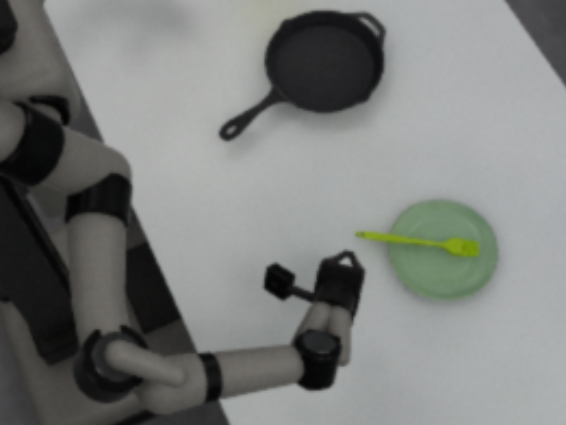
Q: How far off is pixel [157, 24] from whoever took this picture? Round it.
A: ~2.0m.
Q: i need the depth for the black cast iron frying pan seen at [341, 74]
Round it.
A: ~1.9m.
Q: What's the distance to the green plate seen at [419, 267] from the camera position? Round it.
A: ~1.8m.
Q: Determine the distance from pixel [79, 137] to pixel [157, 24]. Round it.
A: ~0.7m.
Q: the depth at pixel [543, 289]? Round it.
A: ~1.8m.
